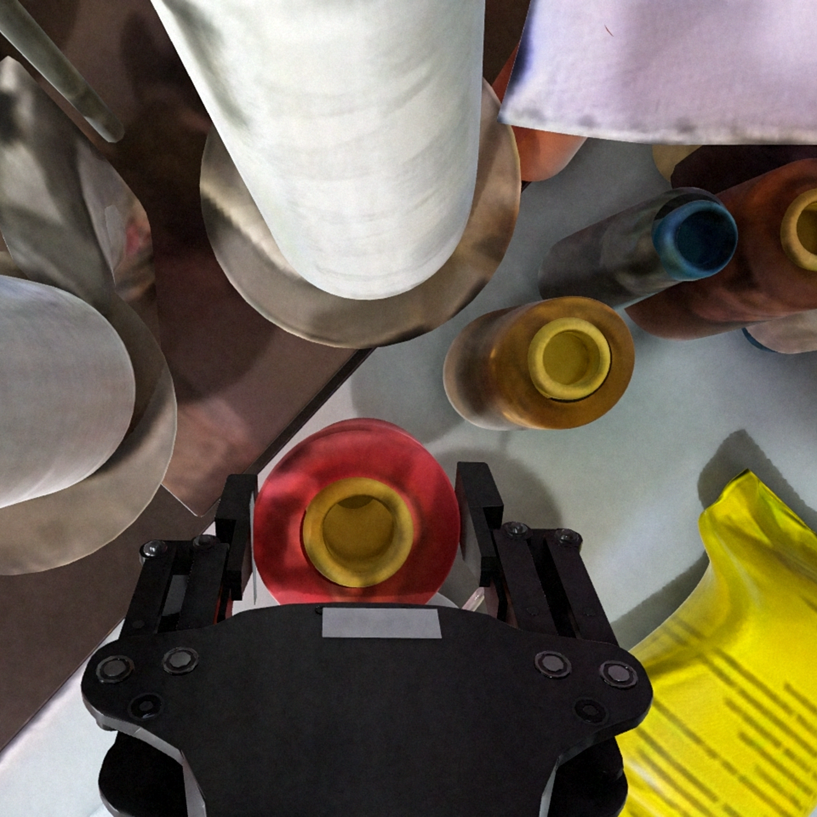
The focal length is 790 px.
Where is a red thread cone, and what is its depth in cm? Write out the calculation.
Location: (366, 473)
Opposite edges: (253, 511), (458, 510)
Size in pixels = √((458 − 253)² + (511 − 510)²) = 205 px
True size ≈ 4.6 cm
Distance from the camera = focal length × true size / size in pixels = 790 × 4.6 / 205 = 17.7 cm
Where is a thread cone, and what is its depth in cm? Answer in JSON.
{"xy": [676, 218], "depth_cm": 22.8}
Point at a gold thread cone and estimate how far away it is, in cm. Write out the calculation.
Location: (492, 370)
Opposite edges: (537, 301), (540, 429)
Size in pixels = √((540 − 537)² + (429 − 301)²) = 128 px
True size ≈ 3.9 cm
Distance from the camera = focal length × true size / size in pixels = 790 × 3.9 / 128 = 24.1 cm
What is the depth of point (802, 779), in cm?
29.9
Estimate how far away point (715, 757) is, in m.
0.30
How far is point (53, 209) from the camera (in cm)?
25.1
